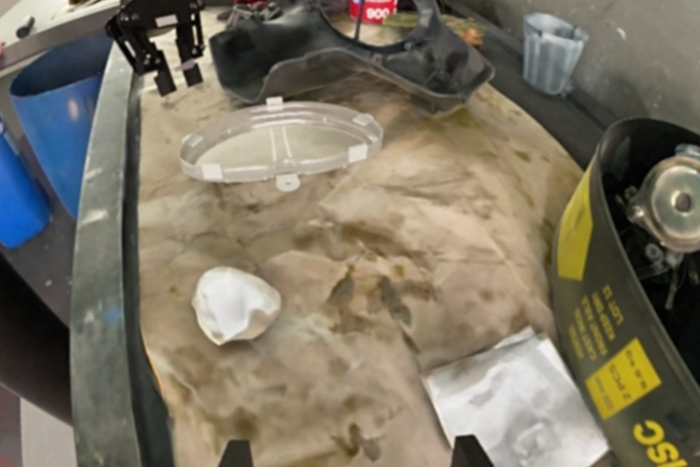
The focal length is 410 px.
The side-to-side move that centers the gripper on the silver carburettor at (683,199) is 0.24 m to the right.
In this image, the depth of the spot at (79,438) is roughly 0.22 m.
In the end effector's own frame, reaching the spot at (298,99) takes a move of 0.04 m to the left, 0.19 m up and 0.37 m forward.
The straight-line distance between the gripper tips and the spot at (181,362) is 0.15 m.
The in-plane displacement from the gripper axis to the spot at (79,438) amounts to 0.17 m to the left and 0.06 m down.
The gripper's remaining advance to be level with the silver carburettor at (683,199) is 0.10 m.
